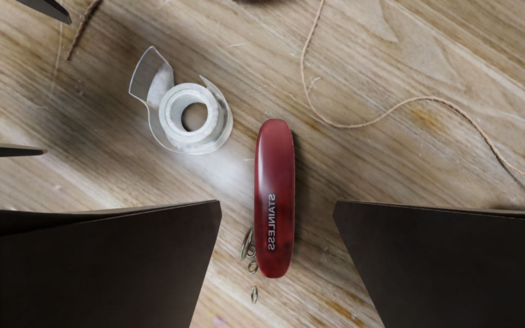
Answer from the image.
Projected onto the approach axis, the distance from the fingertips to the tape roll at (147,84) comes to 9.1 centimeters.
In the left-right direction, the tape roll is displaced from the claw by 10.2 centimeters left.
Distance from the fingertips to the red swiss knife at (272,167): 3.4 centimeters.
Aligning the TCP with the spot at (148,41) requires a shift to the left.
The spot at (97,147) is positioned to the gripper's left.
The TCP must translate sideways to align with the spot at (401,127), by 11.0 centimeters right.
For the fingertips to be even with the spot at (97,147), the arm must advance 6.8 centimeters.
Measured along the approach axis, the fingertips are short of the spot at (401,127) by 7.8 centimeters.
